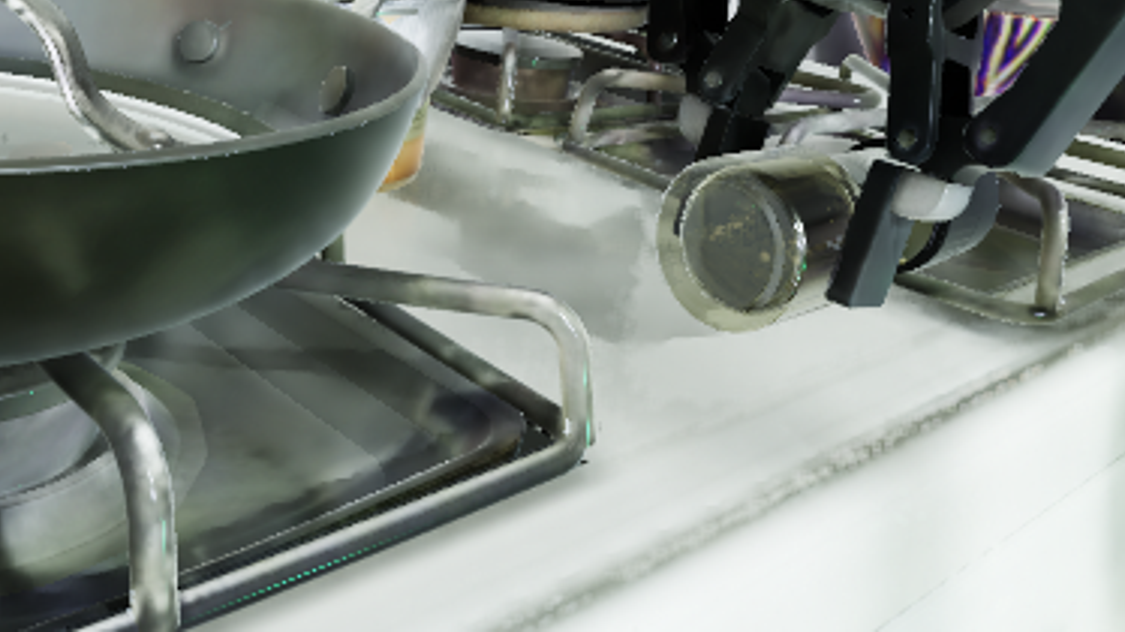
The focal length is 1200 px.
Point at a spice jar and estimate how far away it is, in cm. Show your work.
Position in the image: (771, 224)
Edges: (780, 144), (780, 322)
Span in the image = 322 - 144 = 178 px
Actual span ≈ 4.5 cm
Distance from the camera = focal length * actual span / span in the image = 1200 * 4.5 / 178 = 30.3 cm
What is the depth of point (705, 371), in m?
0.32
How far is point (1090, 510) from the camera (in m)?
0.34
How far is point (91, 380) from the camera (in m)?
0.20
